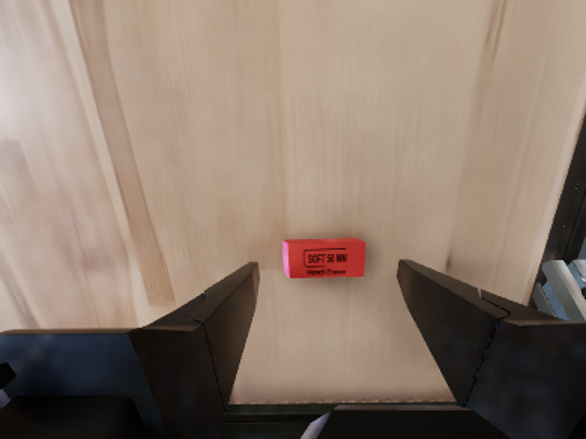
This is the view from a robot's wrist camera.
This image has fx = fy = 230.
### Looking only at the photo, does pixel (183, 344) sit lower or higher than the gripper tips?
lower

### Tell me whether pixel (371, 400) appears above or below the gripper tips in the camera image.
below

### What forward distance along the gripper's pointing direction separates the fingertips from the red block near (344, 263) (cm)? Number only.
1.2

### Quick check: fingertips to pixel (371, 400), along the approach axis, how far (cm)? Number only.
1.0

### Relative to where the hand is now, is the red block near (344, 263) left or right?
right

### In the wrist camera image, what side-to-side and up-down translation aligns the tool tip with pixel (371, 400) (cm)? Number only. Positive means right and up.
[3.8, -11.0]

